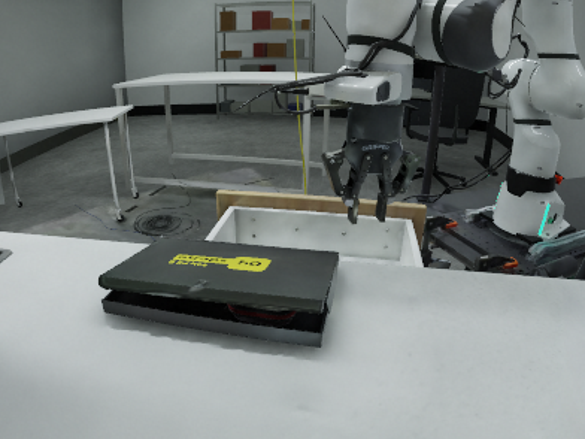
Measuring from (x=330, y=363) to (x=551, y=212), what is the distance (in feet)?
2.442

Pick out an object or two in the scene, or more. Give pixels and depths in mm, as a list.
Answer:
- black box (185, 288): 415 mm

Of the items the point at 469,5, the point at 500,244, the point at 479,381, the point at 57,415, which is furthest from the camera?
the point at 500,244

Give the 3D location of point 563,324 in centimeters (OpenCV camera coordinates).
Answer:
(32.7, 12.1, 42.6)

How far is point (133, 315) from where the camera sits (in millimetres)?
439

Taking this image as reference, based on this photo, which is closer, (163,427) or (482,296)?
(163,427)

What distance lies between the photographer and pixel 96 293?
1.588 feet

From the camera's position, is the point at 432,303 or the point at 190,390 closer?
the point at 190,390

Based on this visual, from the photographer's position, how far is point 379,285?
50.9cm

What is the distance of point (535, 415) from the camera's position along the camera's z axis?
0.308m

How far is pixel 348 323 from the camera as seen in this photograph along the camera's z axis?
17.39 inches

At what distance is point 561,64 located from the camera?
0.680 metres

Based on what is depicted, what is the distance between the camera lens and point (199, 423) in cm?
31.4

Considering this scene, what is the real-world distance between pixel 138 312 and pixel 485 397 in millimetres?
367

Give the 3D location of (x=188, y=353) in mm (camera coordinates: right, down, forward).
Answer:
(-103, 131, 394)

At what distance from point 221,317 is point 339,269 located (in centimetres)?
17.5

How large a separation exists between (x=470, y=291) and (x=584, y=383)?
18.9 cm

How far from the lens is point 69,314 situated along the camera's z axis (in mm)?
442
